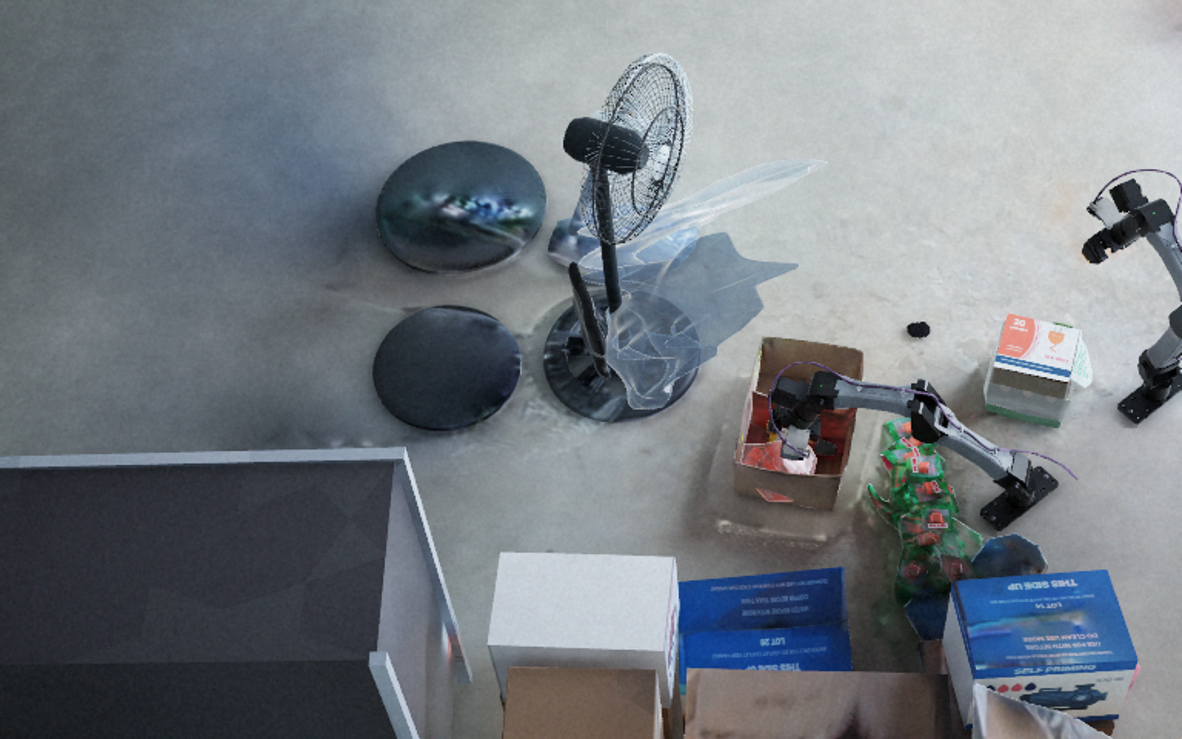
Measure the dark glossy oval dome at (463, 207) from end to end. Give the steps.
Actual span ≈ 46.6 cm
Edges: (375, 207), (546, 207)
Span in pixels = 546 - 375 = 171 px
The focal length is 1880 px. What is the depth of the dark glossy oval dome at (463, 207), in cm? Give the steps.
Distance = focal length · actual span / span in pixels = 1880 · 46.6 / 171 = 512.3 cm
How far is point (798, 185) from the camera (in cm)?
506.9
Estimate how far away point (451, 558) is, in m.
4.501
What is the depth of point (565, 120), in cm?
526.3
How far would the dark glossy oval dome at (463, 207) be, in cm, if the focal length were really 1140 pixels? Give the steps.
Distance = focal length · actual span / span in pixels = 1140 · 46.6 / 171 = 310.7 cm
